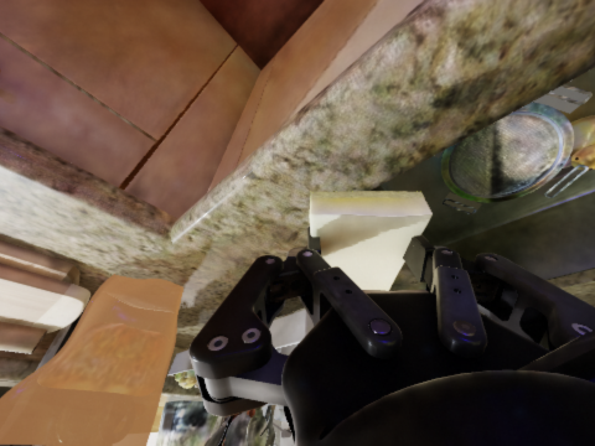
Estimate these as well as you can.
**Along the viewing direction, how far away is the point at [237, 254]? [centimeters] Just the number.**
32.6

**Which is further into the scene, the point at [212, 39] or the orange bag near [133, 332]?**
point at [212, 39]

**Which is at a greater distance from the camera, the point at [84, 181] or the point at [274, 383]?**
point at [84, 181]

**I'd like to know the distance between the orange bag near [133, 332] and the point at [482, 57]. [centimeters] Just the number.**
45.1

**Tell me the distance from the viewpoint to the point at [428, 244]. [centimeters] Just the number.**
12.8

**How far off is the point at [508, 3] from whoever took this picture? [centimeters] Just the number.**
12.0

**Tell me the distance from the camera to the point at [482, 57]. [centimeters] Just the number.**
13.9

